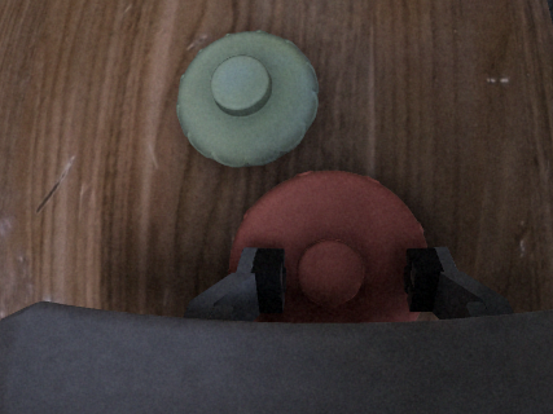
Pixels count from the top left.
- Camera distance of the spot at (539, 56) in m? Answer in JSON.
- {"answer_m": 0.199}
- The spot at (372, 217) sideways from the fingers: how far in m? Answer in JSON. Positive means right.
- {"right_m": 0.012}
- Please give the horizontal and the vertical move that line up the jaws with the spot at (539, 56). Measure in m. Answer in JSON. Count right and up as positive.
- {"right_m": 0.110, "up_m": 0.068}
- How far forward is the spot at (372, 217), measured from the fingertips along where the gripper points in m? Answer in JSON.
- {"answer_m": 0.022}
